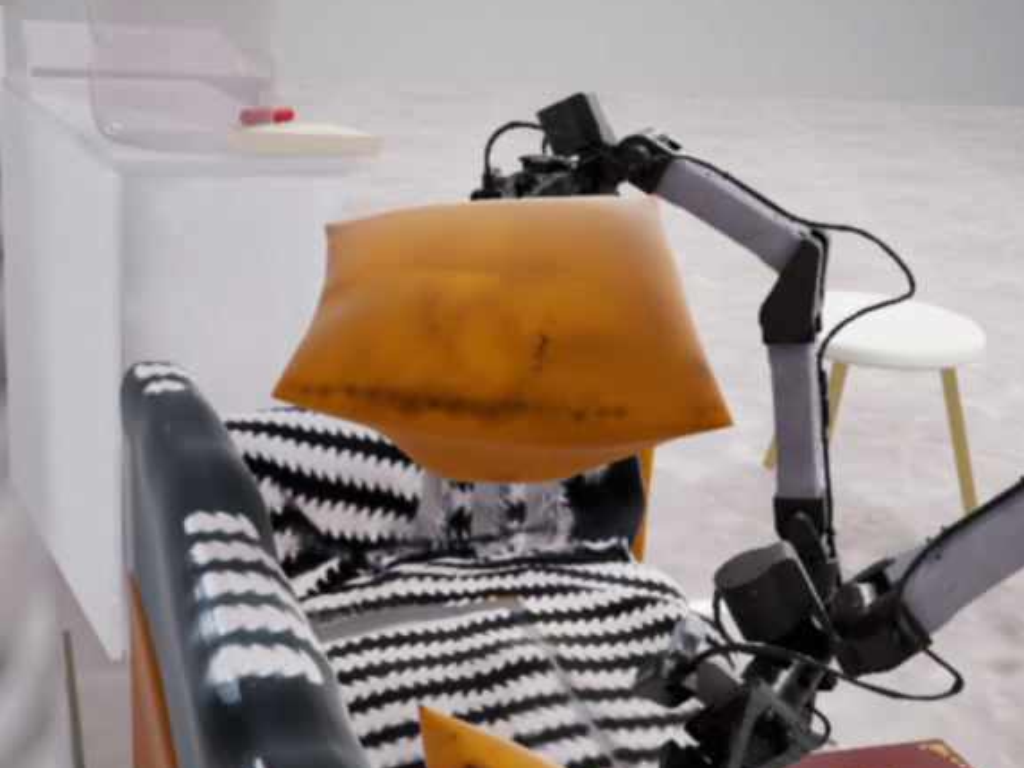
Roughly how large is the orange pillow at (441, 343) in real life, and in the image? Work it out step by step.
Real size ~ 36.2 cm
Endpoints: (295, 349), (699, 334)
Size in pixels = sqrt((699 - 295)**2 + (349 - 334)**2) = 404 px
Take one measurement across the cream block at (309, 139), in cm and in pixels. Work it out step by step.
Real size ~ 22.5 cm
Endpoints: (234, 137), (381, 141)
Size in pixels = sqrt((381 - 234)**2 + (141 - 137)**2) = 147 px
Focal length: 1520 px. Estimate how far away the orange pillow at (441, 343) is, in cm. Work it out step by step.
Distance = focal length * real size / size in pixels = 1520 * 36.2 / 404 = 136.2 cm
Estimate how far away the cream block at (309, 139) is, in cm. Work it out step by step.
Distance = focal length * real size / size in pixels = 1520 * 22.5 / 147 = 232.7 cm
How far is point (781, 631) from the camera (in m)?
1.258
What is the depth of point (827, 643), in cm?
129.2
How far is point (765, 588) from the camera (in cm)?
124.5
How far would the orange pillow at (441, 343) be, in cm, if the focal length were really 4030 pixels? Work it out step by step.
Distance = focal length * real size / size in pixels = 4030 * 36.2 / 404 = 361.1 cm
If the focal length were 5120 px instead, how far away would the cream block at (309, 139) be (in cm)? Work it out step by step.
Distance = focal length * real size / size in pixels = 5120 * 22.5 / 147 = 783.7 cm
